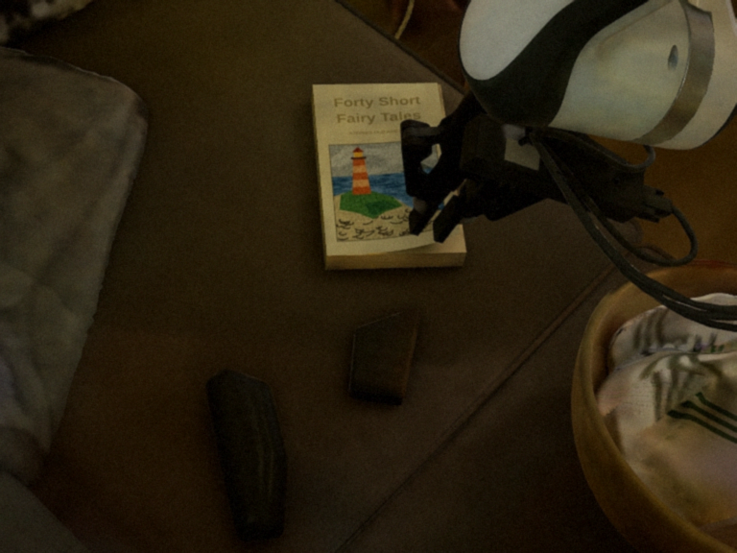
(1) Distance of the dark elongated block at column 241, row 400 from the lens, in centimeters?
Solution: The dark elongated block at column 241, row 400 has a depth from the camera of 97.8cm.
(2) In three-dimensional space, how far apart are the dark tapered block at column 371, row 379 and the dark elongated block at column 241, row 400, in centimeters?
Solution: Going straight from the dark tapered block at column 371, row 379 to the dark elongated block at column 241, row 400 covers 11.8cm.
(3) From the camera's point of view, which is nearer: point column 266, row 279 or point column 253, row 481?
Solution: When point column 266, row 279 and point column 253, row 481 are compared by distance to the camera, the closer is point column 253, row 481.
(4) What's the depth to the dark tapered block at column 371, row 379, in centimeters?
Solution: Looking through the camera, the dark tapered block at column 371, row 379 is about 103.2cm away.
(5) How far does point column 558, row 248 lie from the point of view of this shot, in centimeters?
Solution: The camera is separated from point column 558, row 248 by 113.9cm.
